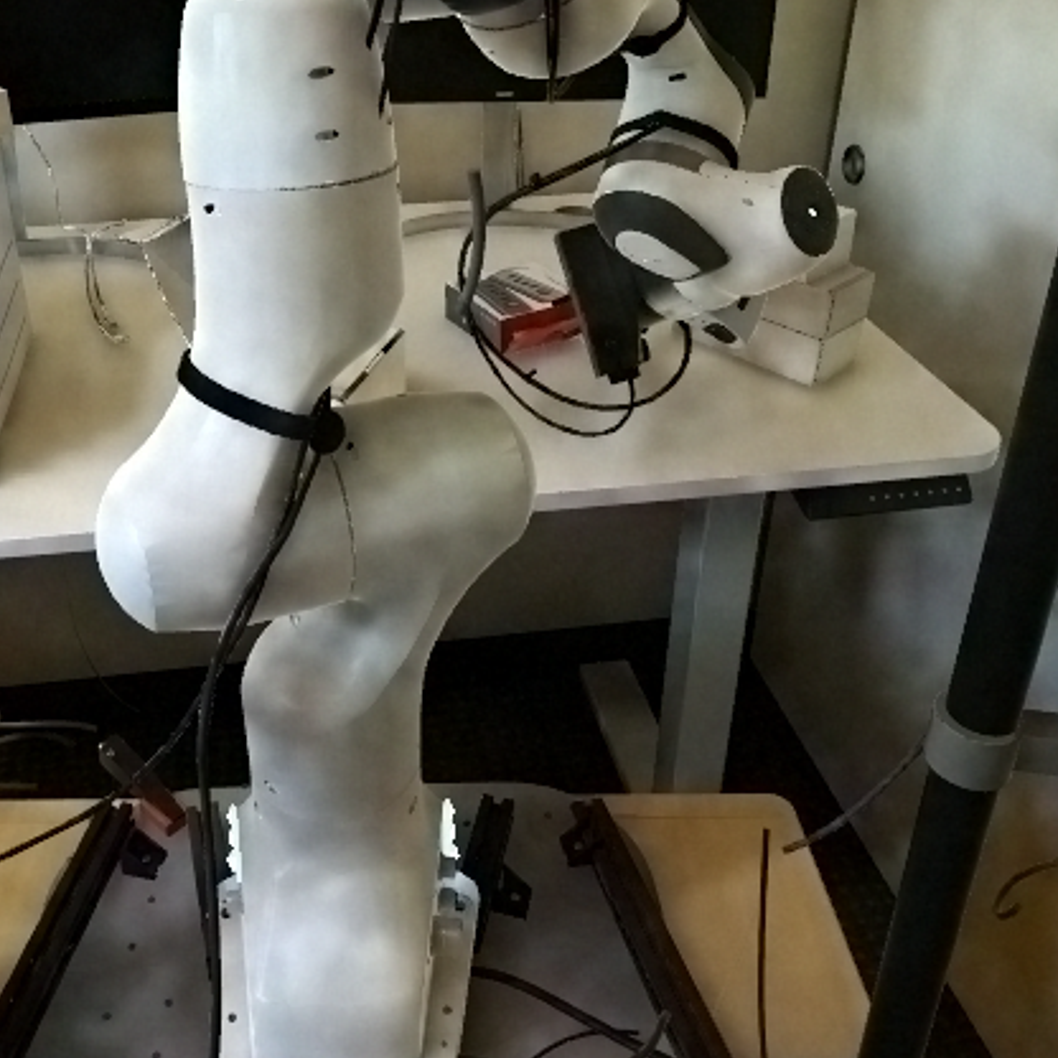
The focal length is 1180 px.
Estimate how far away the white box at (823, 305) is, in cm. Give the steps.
Physical span ≈ 10.0 cm
Edges: (773, 320), (872, 291)
Span in the image = sqrt((872 - 773)^2 + (320 - 291)^2) = 103 px
Distance from the camera = focal length * physical span / span in the image = 1180 * 10.0 / 103 = 114.6 cm
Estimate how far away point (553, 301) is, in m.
1.204
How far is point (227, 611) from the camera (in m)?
0.620
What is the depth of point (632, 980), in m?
0.798
